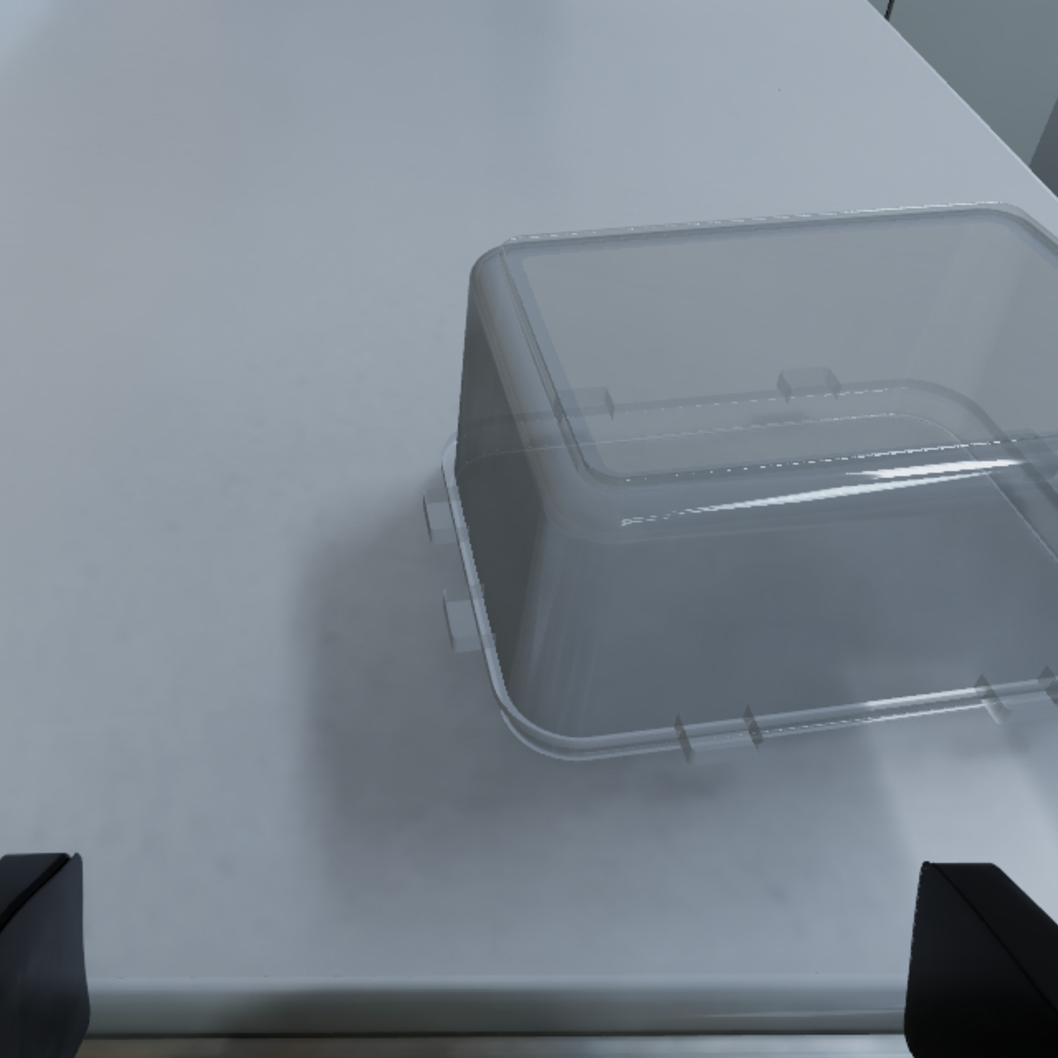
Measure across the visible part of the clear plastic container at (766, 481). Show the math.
Physical size ≈ 13.8 cm
Edge pixels: (828, 211), (868, 723)
Apparent size = √((868 - 828)² + (723 - 211)²) = 514 px
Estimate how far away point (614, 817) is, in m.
0.233
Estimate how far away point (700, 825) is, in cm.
23.1
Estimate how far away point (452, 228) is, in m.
0.436
